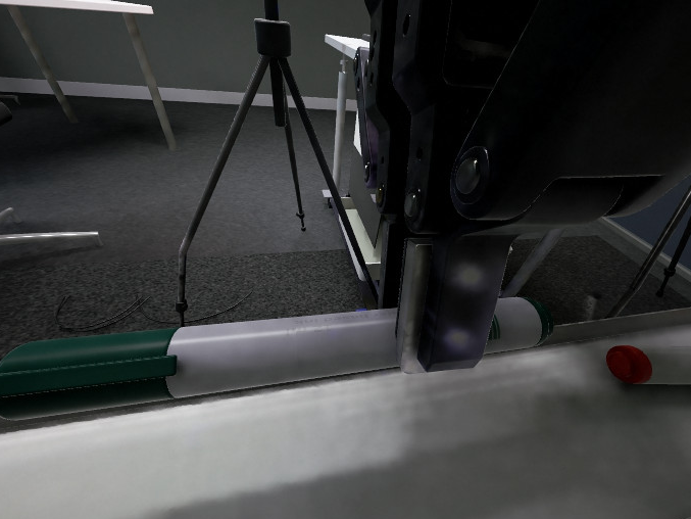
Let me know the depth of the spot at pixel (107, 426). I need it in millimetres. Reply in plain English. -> It's about 103 millimeters away.
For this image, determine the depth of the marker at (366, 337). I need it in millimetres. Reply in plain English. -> I'd estimate 73 millimeters.
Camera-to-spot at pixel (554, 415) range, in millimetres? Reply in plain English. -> I'd estimate 116 millimeters.
